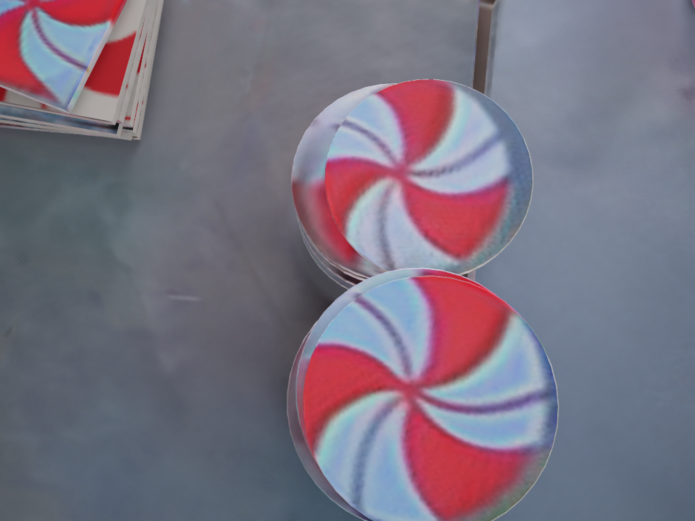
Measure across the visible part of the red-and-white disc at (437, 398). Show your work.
Physical size ≈ 9.8 cm
Endpoints: (302, 398), (557, 398)
Apparent size = 557 - 302 = 255 px
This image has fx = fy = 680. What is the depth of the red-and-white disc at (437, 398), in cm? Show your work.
Distance from the camera = focal length × physical size / apparent size = 680 × 9.8 / 255 = 26.1 cm
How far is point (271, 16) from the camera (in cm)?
42.5
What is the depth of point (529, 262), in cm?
39.4
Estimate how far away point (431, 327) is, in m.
0.267
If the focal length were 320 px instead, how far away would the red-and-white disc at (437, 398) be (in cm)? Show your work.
Distance from the camera = focal length × physical size / apparent size = 320 × 9.8 / 255 = 12.3 cm
